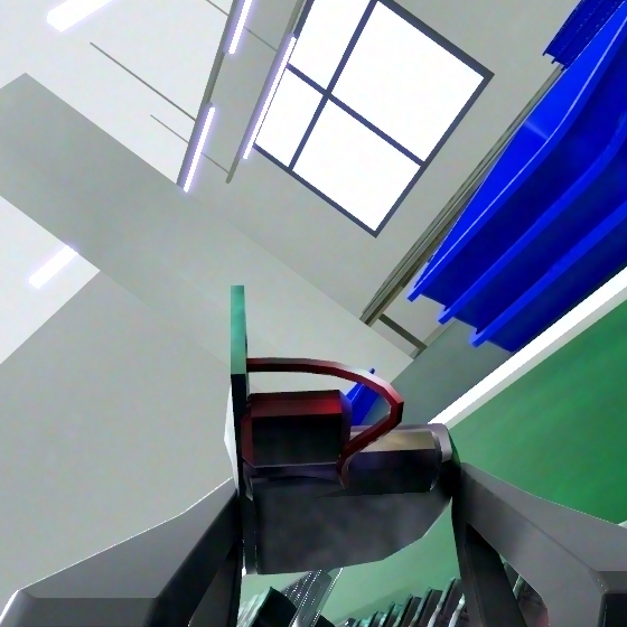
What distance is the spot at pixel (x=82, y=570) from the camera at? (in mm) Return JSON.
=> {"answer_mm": 104}
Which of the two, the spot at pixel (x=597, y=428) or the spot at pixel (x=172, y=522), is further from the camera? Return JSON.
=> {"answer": "spot at pixel (x=597, y=428)"}
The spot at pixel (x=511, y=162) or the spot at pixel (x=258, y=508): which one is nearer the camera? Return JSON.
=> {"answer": "spot at pixel (x=258, y=508)"}
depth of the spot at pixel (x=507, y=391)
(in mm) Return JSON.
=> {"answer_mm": 859}
